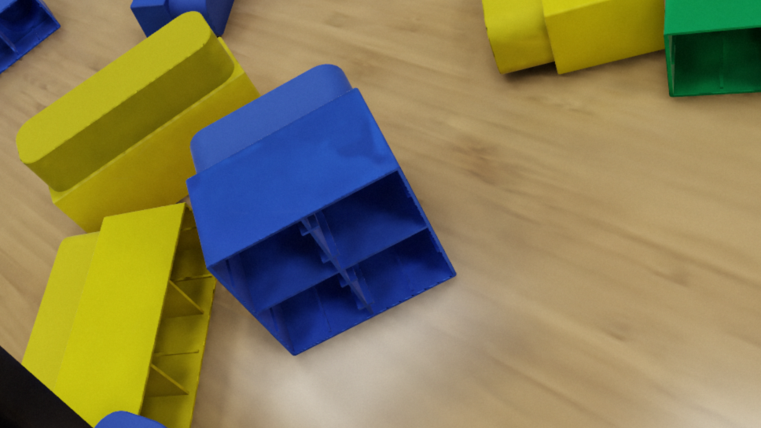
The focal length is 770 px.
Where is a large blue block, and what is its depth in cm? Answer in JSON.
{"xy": [329, 186], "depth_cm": 22.1}
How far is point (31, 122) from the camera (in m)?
0.316
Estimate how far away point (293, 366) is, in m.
0.266
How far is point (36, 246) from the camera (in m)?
0.362
